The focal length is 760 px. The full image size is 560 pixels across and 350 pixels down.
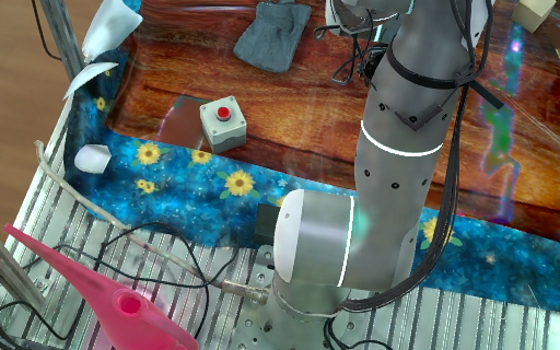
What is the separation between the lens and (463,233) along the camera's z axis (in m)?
1.49

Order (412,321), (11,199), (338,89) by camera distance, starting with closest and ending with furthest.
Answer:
(412,321), (338,89), (11,199)

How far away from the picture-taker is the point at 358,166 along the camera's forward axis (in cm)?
93.1

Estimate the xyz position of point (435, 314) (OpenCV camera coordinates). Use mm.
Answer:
(291, 260, 1420)

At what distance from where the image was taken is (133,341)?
4.004 feet

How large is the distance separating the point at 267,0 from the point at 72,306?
785 millimetres

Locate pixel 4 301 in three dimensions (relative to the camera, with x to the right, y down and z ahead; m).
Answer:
(-0.501, 0.230, 1.386)

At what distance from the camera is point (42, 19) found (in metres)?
2.55

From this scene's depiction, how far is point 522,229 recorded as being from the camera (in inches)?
59.16

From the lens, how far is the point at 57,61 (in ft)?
8.14

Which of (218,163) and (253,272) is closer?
(253,272)

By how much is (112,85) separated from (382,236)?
82.3 centimetres

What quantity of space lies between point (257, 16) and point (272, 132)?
10.89 inches

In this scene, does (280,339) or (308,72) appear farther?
(308,72)

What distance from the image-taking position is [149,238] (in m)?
1.46

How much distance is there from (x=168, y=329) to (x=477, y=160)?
755mm

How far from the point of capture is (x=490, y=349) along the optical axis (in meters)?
1.40
